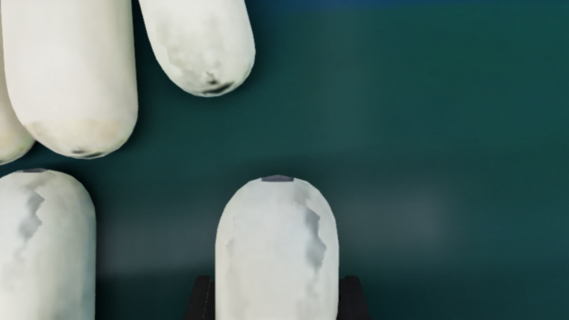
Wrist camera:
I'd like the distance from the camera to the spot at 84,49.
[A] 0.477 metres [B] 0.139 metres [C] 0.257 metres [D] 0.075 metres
[B] 0.139 metres
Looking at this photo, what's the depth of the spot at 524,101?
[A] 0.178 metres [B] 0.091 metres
[A] 0.178 metres
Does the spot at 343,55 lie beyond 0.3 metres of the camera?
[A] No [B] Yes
[A] No
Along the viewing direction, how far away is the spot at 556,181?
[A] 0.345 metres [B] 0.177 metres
[B] 0.177 metres
